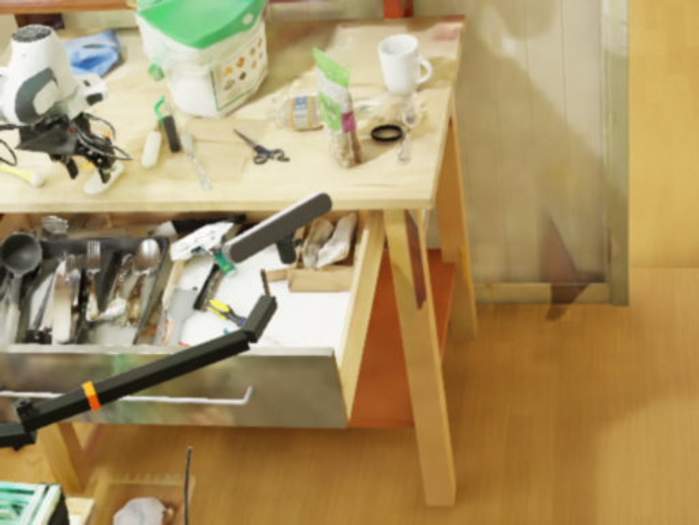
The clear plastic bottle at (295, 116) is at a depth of 2.74m.
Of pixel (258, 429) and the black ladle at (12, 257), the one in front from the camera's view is the black ladle at (12, 257).
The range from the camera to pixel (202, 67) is 2.74m.
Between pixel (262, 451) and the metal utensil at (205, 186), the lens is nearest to the metal utensil at (205, 186).
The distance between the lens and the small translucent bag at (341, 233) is 2.75m.
